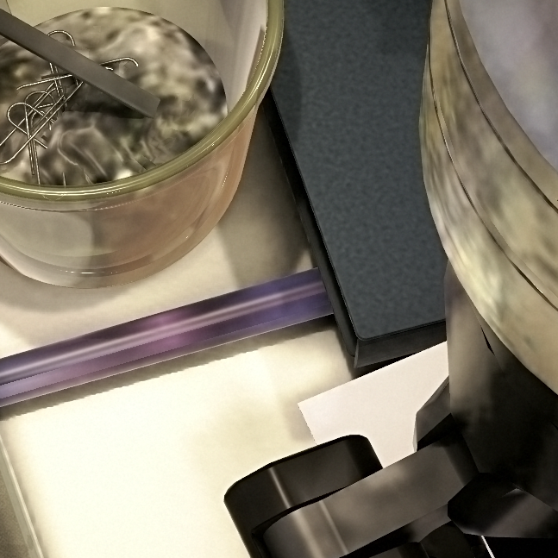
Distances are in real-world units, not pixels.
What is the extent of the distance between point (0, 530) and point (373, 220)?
0.104 meters

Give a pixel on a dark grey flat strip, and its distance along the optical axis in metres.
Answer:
(116, 91), 0.465 metres

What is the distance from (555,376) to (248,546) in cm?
9.2

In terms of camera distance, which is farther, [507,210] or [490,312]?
[490,312]

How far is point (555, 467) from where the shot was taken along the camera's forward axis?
27.0 centimetres

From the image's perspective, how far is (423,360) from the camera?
43.6 cm

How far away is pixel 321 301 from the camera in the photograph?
46.6cm

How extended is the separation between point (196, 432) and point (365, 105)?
8.1 centimetres

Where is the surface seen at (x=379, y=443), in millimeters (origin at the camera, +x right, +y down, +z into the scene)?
(20, 33, 429)

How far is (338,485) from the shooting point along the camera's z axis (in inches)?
12.23

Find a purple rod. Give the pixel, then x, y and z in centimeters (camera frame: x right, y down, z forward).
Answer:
(247, 321), at (-0.7, 0.9, 46.4)

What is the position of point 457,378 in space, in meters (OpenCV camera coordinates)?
(0.024, 0.014, 0.290)

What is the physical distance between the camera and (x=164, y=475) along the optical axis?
0.461 m

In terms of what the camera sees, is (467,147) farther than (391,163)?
No

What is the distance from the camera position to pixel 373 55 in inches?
18.43

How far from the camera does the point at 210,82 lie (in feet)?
1.570

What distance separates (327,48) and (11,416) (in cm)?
10.7

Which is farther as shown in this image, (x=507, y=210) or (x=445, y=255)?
(x=445, y=255)

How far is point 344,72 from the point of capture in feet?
1.529
